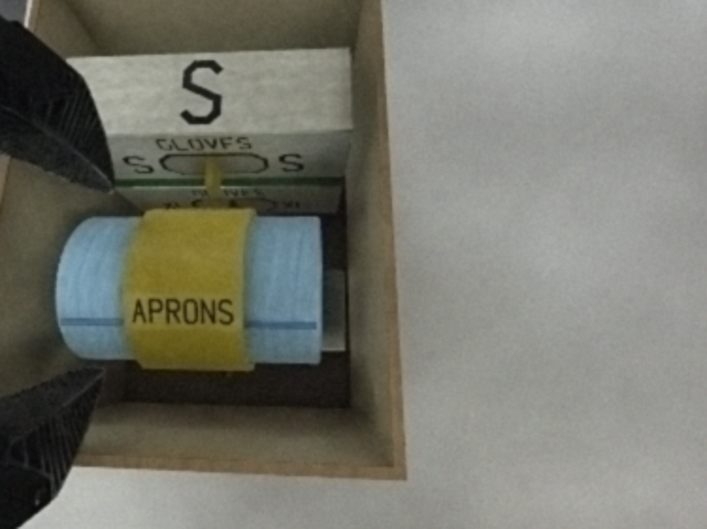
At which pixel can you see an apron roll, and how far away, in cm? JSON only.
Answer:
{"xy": [289, 339], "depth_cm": 17.5}

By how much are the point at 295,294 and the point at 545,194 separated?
246mm

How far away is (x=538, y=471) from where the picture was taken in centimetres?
31.0

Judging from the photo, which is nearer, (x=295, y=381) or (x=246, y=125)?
(x=246, y=125)

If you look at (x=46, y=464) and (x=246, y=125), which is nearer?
(x=46, y=464)

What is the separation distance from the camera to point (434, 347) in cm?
31.6

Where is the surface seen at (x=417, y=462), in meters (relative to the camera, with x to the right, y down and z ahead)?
(0.032, 0.124, 0.301)

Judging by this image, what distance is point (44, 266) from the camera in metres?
0.182

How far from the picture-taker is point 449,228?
33.3cm

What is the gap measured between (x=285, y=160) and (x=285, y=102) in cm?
3.4

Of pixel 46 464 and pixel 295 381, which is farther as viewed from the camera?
pixel 295 381

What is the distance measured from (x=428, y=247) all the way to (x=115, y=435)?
23.4 centimetres

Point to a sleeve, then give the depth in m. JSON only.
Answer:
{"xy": [202, 313], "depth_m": 0.161}

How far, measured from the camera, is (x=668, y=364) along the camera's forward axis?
33.4cm

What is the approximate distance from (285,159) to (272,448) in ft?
0.437

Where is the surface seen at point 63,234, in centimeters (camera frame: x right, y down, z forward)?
(-15.4, -1.7, 19.6)

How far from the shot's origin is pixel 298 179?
241 millimetres

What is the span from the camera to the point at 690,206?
35.8 cm

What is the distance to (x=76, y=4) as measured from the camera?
192 millimetres
